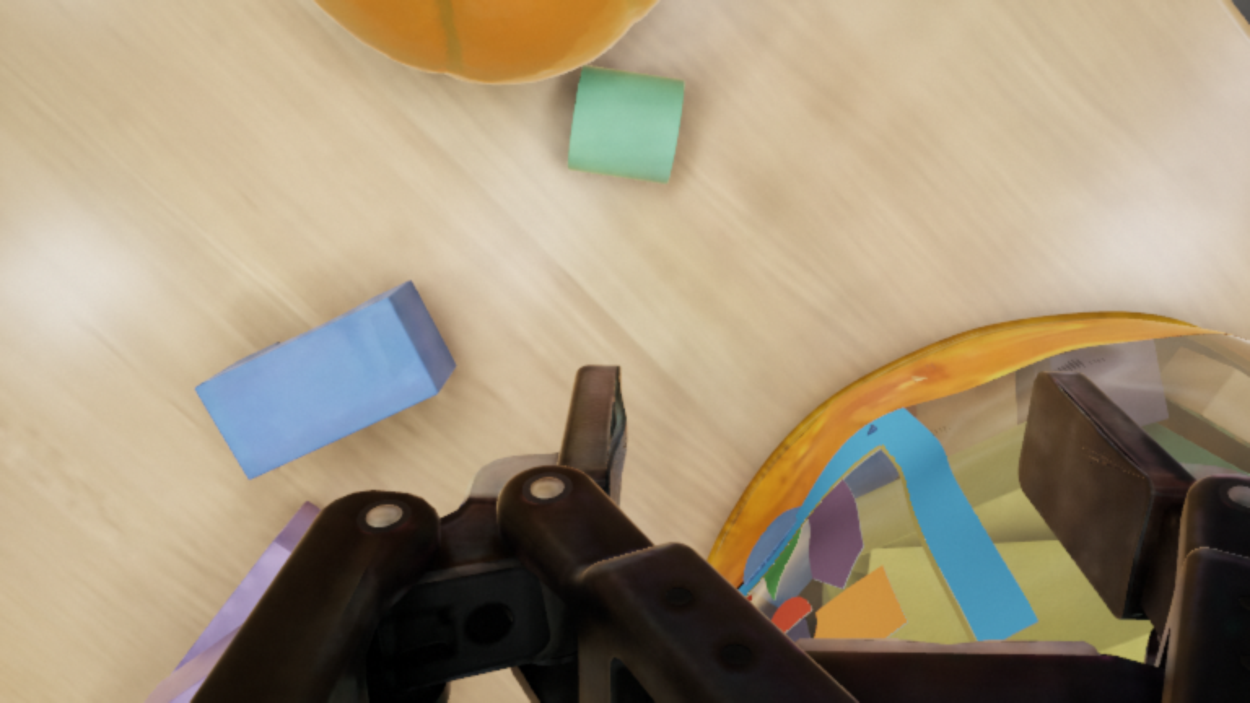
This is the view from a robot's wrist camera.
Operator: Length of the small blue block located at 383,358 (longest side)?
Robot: It comes to about 3.2 in.
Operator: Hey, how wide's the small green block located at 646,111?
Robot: It's about 1.4 in across.
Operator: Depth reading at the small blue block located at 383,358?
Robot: It's roughly 12.7 in from the lens.
